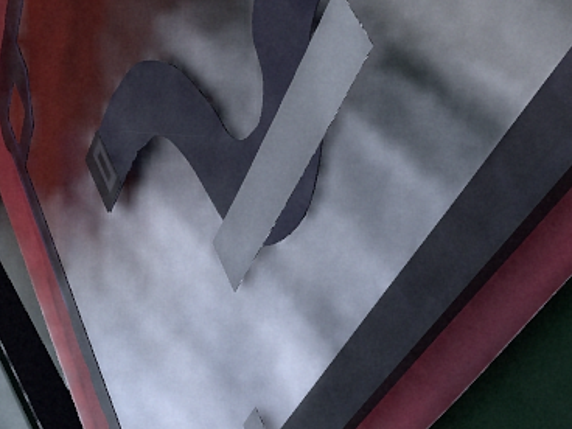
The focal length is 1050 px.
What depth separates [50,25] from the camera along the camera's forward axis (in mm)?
243

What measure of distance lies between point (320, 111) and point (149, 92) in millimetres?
57

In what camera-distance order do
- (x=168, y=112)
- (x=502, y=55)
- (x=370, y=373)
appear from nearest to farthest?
(x=502, y=55), (x=370, y=373), (x=168, y=112)

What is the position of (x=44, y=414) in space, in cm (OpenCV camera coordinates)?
(-8.7, 7.2, 37.2)

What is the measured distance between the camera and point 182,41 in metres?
0.18

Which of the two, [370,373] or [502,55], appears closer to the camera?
[502,55]

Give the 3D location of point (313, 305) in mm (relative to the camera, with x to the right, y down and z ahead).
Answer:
(4, 14, 157)

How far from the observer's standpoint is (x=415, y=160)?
0.13 m

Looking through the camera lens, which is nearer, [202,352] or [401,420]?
[401,420]

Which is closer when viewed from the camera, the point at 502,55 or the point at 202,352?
the point at 502,55

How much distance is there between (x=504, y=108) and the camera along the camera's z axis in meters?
0.12

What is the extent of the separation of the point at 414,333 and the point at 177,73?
0.07m

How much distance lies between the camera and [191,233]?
0.19 metres

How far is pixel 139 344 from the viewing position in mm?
224

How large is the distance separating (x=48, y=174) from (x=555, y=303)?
0.16 meters

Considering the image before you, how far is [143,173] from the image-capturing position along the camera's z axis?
20.7cm

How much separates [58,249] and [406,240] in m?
0.15

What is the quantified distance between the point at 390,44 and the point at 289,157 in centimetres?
2.9

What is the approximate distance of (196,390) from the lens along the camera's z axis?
200 millimetres

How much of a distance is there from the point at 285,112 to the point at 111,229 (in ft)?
0.28

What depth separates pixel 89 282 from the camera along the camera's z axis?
24.7 cm

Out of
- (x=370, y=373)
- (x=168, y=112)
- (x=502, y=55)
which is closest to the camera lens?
(x=502, y=55)

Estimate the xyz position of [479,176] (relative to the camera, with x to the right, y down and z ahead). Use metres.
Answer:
(0.021, -0.004, 0.120)
